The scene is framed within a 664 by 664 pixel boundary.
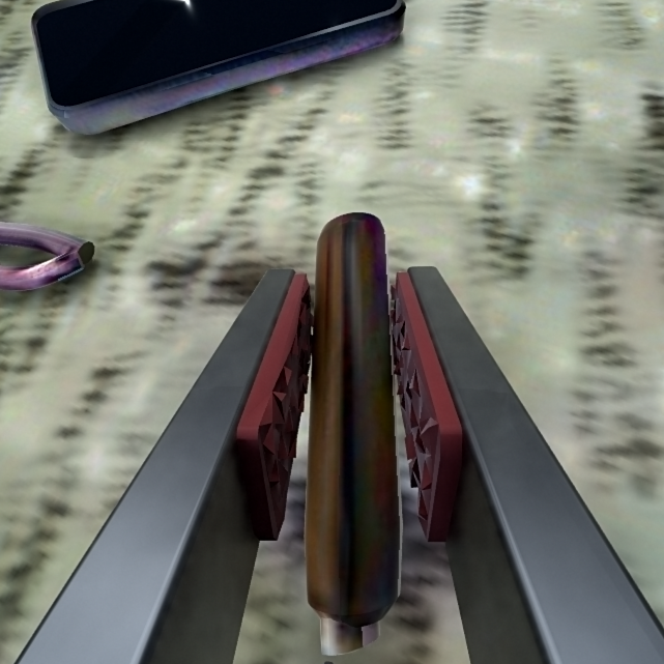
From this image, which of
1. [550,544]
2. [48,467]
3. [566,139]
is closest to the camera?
[550,544]

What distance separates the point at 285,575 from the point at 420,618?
0.03 meters

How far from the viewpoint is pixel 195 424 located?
0.116ft

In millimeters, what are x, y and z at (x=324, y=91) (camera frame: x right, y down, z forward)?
(-3, -97, 143)

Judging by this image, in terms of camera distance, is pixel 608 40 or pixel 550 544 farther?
pixel 608 40

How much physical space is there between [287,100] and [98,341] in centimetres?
11.2

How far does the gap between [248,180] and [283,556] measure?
11.7 cm

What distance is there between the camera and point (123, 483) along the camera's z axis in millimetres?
104

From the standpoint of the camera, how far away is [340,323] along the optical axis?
0.212 ft

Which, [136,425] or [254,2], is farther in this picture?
[254,2]

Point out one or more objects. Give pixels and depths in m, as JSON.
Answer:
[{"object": "brown handled awl", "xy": [341, 497], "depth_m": 0.055}, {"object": "black smartphone", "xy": [351, 8], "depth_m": 0.138}]

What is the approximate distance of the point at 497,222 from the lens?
11.9 cm

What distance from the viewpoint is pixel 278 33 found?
0.14 metres

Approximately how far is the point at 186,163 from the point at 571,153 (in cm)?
13.9

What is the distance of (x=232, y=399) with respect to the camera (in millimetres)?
38

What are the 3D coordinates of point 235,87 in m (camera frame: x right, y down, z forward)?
(-0.038, -0.097, 0.142)

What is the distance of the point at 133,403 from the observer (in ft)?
0.36

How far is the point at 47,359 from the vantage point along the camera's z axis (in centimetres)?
11.6
